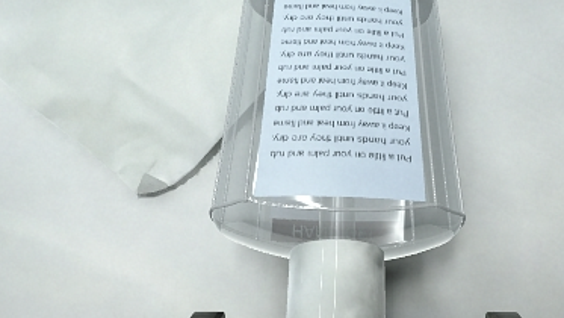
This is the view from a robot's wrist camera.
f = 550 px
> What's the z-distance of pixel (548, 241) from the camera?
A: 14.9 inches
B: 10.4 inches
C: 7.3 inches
C
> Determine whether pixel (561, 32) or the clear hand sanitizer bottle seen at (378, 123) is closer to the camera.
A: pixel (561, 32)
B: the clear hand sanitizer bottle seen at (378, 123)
B
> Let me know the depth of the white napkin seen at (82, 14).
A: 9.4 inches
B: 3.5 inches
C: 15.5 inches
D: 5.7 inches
A
